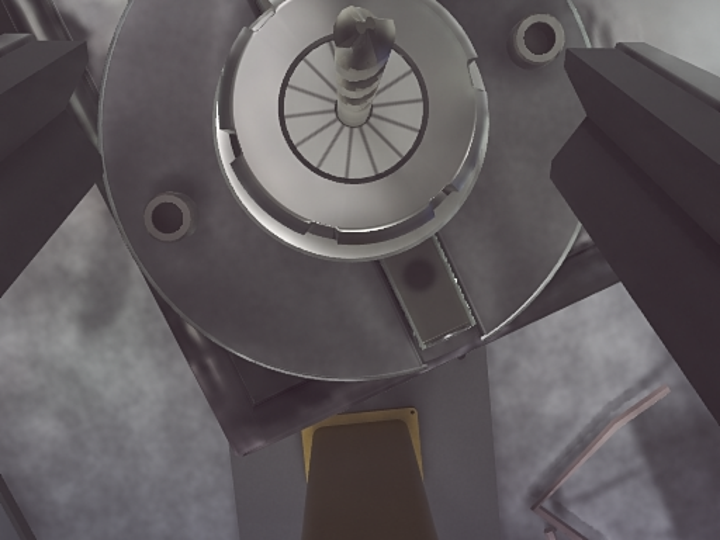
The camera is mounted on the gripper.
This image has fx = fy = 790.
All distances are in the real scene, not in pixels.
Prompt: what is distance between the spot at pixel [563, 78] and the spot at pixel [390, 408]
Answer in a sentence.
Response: In the real scene, the spot at pixel [563, 78] and the spot at pixel [390, 408] are separated by 115.2 centimetres, point to point.

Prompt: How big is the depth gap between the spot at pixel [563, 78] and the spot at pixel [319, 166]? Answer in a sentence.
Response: The extra depth of the spot at pixel [563, 78] over the spot at pixel [319, 166] is 6.0 centimetres.

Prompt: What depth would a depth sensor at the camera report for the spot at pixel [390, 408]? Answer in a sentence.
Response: In this image, the depth of the spot at pixel [390, 408] is roughly 132.1 centimetres.

